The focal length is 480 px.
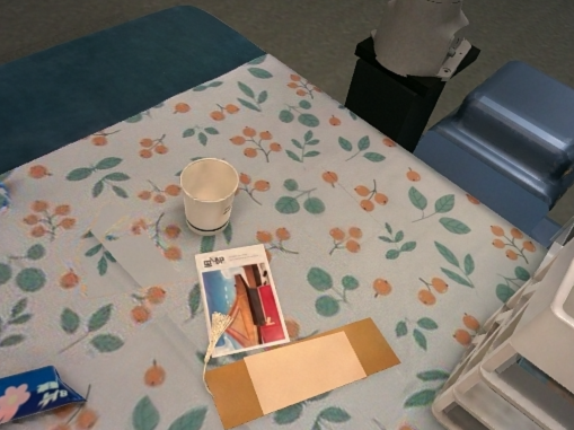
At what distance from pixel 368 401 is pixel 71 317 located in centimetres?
35.2

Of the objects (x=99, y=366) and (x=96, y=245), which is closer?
(x=99, y=366)

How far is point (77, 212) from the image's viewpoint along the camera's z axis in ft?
2.12

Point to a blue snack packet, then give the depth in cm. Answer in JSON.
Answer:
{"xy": [45, 383], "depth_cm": 46.9}

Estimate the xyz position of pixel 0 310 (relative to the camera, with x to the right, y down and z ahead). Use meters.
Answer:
(-0.327, 0.109, 0.549)

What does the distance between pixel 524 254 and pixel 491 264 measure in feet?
0.20

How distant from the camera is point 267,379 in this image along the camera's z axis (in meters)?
0.54

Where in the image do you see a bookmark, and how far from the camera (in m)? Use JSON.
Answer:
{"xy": [361, 340], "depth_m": 0.583}

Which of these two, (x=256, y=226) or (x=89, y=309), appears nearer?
(x=89, y=309)

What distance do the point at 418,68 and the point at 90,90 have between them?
0.58 m

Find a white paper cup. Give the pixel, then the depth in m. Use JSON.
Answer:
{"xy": [210, 212], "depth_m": 0.603}

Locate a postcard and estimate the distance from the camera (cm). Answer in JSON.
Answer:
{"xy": [253, 294], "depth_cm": 60.2}

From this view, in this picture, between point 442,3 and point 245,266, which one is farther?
point 442,3

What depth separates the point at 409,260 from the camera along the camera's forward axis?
0.67m

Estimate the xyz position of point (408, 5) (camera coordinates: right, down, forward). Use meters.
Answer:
(0.211, -0.363, 0.833)

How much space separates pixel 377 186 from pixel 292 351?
30.3 centimetres

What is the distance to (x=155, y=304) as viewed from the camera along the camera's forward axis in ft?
1.90

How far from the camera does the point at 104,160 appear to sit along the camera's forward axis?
708 mm

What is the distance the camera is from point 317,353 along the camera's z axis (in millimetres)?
565

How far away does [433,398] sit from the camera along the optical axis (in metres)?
0.55

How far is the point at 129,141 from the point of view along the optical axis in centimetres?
73.8
